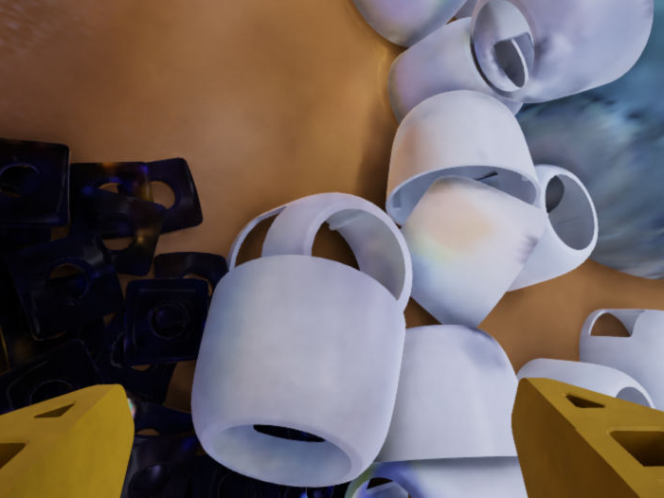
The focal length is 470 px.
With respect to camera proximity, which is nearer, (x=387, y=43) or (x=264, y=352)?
(x=264, y=352)

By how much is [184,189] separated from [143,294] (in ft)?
0.14

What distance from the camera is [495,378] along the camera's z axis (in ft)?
0.54

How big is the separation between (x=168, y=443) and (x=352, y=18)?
22.1cm

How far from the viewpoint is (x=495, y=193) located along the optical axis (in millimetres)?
194

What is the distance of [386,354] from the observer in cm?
13.7

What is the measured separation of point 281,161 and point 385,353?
0.11 meters

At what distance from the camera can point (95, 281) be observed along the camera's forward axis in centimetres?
14.9

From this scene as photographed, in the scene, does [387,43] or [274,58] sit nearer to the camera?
[274,58]

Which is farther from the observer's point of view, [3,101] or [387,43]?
[387,43]

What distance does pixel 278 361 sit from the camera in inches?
4.77

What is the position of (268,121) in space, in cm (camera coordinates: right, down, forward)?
(-2.8, -5.7, 21.2)

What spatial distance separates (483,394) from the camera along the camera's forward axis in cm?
16.0

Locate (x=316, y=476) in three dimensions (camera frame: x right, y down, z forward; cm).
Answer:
(-0.5, 7.2, 15.1)

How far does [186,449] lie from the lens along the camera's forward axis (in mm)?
152

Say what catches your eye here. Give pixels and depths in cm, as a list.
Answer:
- tumbled white housing [451,244]: 18.2 cm

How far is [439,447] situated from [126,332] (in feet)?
0.35

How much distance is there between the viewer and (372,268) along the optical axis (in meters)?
0.21
